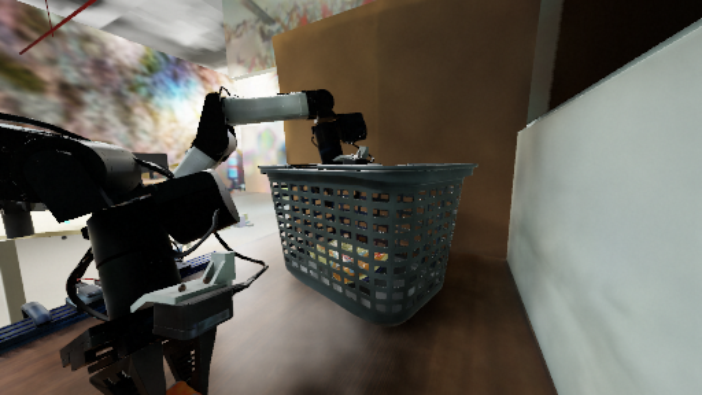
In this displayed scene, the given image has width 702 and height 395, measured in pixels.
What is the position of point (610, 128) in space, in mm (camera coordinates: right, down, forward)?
(238, -63, 212)

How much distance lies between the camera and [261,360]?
33.9cm

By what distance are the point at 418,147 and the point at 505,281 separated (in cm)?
43.7

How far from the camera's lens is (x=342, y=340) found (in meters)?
0.373

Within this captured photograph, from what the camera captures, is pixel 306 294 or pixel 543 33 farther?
pixel 543 33

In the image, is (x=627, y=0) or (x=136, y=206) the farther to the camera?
(x=627, y=0)

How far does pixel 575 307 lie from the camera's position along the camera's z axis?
10.07 inches

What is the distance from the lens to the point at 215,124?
0.479 meters

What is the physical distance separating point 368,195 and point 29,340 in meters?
0.600

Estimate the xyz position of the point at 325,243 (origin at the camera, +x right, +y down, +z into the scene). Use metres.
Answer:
(-0.046, 0.084, 0.424)

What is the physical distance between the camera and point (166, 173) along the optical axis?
267 millimetres

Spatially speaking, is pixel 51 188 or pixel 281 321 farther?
pixel 281 321

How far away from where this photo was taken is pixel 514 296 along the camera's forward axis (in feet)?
1.592

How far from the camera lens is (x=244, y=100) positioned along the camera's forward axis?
504mm

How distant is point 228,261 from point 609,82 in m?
0.390

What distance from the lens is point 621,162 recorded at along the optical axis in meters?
0.194

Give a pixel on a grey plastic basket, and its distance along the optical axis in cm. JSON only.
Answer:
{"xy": [366, 302], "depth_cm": 42.7}

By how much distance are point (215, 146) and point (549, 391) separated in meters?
0.664
